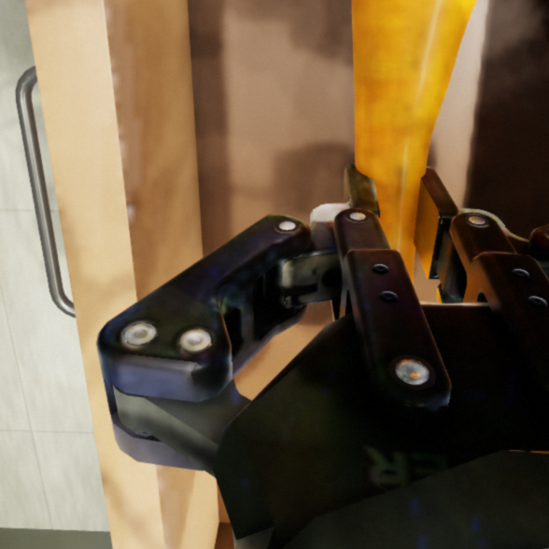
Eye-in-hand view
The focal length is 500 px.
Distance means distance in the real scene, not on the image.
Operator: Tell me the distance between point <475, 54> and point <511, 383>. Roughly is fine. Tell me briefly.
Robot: Looks like 6 inches.
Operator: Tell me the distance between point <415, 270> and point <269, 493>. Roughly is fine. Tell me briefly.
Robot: Looks like 7 inches.
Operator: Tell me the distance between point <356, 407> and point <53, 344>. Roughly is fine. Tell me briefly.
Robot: Looks like 50 inches.
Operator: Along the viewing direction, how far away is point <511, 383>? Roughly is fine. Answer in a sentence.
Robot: The camera is 3 inches from point <511, 383>.
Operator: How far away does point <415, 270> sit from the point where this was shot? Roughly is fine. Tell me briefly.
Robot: Roughly 9 inches from the viewpoint.
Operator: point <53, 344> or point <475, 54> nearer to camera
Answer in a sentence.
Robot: Point <475, 54> sits closer.
